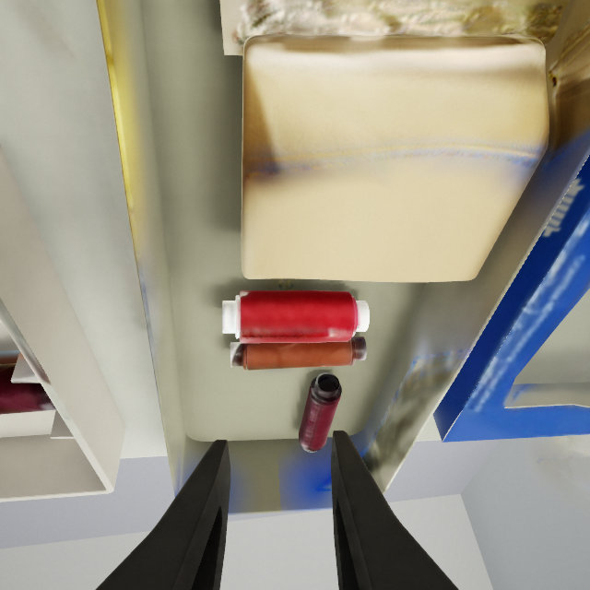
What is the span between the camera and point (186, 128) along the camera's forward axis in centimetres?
14.1

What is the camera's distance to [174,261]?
0.18m

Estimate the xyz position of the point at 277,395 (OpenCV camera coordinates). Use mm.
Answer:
(-10, 54, 246)

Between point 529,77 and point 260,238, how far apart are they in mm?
81

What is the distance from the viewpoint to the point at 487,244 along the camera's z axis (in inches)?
5.62

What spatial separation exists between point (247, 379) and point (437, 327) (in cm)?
9.9

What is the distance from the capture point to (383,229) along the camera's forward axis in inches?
5.32

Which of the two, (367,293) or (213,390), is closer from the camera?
(367,293)

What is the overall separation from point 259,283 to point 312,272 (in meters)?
0.04

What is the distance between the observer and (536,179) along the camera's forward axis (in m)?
0.13

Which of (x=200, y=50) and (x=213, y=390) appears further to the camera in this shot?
(x=213, y=390)

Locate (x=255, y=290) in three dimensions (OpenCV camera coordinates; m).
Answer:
(-0.016, -0.002, 0.184)

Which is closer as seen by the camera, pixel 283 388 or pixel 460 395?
pixel 460 395

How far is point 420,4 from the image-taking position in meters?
0.10

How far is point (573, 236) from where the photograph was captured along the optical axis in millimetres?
139

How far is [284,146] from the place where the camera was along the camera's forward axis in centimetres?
11.9

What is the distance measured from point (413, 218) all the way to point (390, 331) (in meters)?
0.09

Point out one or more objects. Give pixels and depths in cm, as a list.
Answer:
- maroon thread spool (320, 414): 23.4 cm
- large red thread spool (303, 324): 17.8 cm
